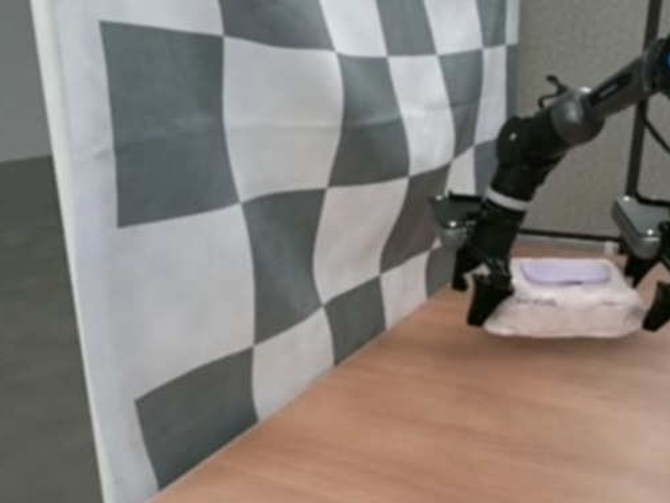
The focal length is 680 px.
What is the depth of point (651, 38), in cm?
123.4
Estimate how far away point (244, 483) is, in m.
0.659
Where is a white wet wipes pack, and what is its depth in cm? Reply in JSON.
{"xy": [588, 300], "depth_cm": 87.1}
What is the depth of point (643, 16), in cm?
122.7
